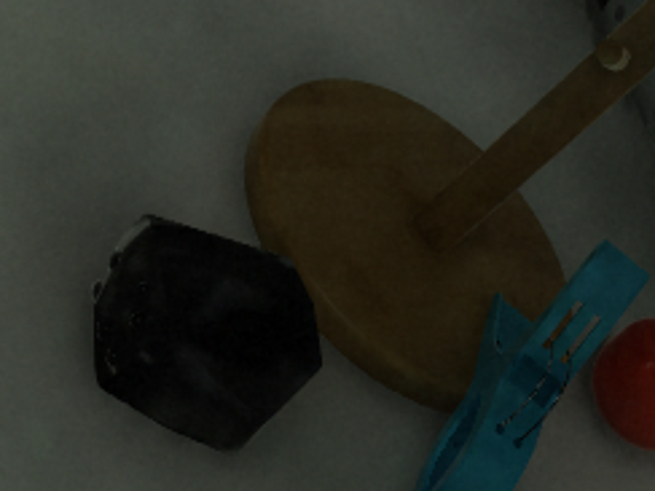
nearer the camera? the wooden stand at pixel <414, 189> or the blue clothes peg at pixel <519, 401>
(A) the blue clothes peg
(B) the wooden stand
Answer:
(A)
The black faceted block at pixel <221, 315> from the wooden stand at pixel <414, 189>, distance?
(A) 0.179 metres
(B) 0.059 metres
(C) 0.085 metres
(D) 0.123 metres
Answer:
(A)
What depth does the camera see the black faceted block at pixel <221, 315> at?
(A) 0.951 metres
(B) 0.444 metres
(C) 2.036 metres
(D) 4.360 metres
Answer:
(B)
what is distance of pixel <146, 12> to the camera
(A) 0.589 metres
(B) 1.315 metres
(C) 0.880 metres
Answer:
(A)
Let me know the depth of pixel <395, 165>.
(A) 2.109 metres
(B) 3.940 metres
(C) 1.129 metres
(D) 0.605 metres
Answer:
(D)
